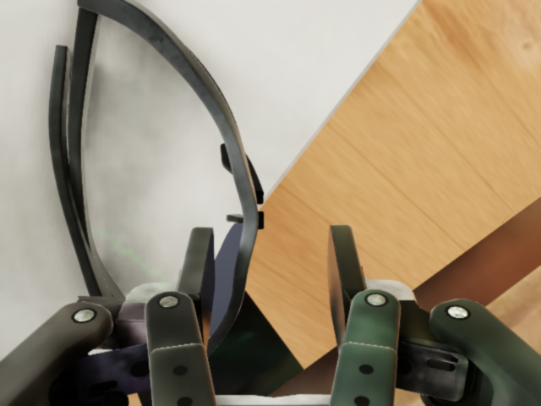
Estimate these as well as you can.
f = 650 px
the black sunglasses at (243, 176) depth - 0.190 metres
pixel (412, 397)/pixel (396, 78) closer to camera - pixel (412, 397)
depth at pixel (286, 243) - 1.196 metres
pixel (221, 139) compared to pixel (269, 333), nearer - pixel (221, 139)
